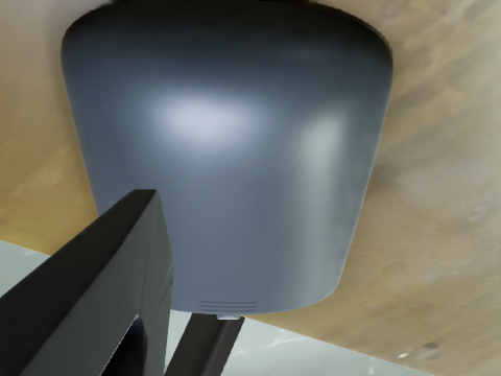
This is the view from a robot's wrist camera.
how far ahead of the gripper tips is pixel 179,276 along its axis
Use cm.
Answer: Roughly 3.6 cm ahead of the tips.
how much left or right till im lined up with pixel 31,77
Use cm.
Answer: Maybe 6.3 cm to the left.
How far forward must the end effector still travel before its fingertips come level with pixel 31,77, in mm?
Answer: 38 mm in the pointing direction.
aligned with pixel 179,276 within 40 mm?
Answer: No.
